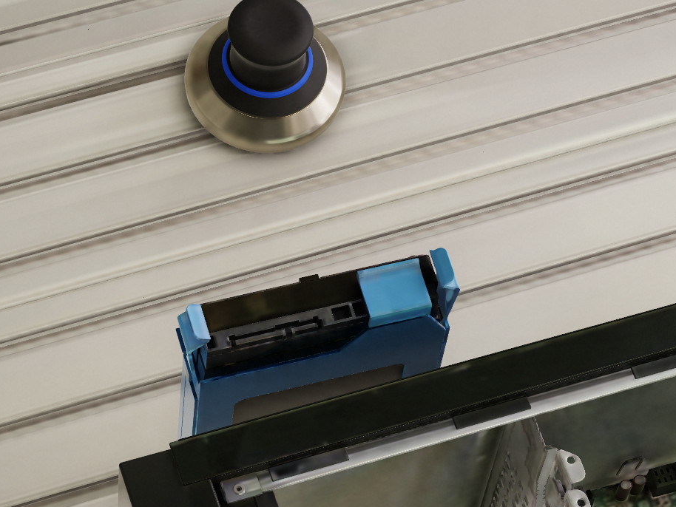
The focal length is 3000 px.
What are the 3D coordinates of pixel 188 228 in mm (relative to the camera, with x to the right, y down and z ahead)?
(-70, -12, 1400)

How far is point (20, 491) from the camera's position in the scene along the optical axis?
132.8 cm

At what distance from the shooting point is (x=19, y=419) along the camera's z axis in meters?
1.347

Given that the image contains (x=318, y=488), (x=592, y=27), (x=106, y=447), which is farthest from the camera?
(x=592, y=27)

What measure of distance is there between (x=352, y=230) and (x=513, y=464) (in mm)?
204

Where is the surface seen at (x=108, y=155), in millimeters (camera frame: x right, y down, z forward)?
(-109, -46, 1419)

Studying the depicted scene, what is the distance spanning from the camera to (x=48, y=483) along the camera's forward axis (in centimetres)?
133.1

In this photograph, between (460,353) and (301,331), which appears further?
(460,353)

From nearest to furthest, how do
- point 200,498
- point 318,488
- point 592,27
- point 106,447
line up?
point 200,498
point 318,488
point 106,447
point 592,27

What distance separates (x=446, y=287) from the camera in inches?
48.05

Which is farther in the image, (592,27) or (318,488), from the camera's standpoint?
(592,27)

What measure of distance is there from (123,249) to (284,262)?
2.95 inches

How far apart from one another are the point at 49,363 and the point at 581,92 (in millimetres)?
295

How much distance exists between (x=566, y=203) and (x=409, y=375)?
186 millimetres

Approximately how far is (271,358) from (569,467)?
0.133m

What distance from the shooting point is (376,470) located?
1.241 m

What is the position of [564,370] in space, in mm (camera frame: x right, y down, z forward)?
(89, 46, 1182)

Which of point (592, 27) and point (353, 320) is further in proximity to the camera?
point (592, 27)

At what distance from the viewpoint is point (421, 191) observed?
1422 millimetres

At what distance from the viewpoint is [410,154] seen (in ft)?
4.735

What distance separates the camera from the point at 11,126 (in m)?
1.420

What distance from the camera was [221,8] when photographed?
146.2cm

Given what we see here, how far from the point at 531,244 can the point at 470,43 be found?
0.115m
